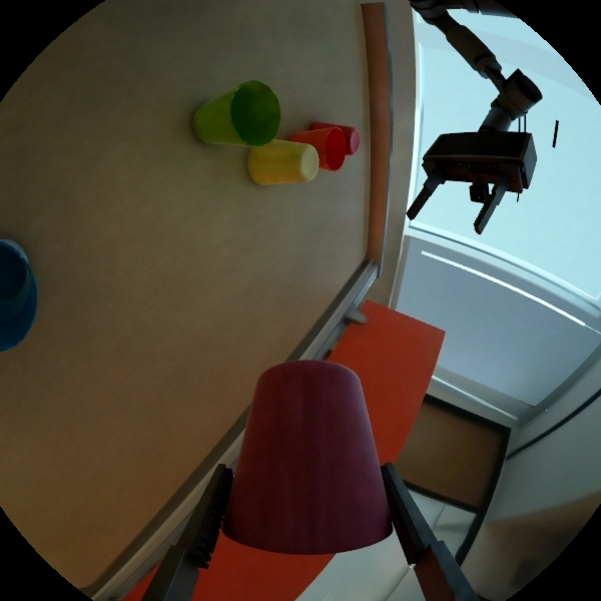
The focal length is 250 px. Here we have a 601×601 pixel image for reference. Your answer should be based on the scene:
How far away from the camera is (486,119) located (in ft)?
0.779

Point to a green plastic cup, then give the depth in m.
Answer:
(235,108), 0.236 m

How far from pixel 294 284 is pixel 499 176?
17.71 inches

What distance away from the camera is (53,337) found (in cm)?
16.7

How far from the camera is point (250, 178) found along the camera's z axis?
0.338 meters

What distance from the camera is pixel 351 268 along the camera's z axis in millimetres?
846

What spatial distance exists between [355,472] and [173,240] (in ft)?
0.976

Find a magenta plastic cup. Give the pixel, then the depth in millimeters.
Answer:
(331, 506), 63 millimeters

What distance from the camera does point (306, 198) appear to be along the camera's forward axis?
475 mm

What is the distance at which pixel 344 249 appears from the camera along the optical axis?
73.4 cm

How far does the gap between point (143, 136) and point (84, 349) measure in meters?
0.242

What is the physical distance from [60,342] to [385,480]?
0.311 m

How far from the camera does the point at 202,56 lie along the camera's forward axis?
0.585 feet

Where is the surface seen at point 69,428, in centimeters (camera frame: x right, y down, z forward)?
(-29.8, 16.3, 19.0)

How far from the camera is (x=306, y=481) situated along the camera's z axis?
0.070m

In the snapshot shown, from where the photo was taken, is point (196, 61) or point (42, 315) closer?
point (42, 315)

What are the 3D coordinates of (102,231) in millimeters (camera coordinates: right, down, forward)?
(-201, -71, 191)

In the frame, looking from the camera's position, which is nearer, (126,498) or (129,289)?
(129,289)

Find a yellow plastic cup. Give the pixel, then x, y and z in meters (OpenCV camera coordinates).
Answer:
(269,169), at (-0.042, -0.182, 0.312)
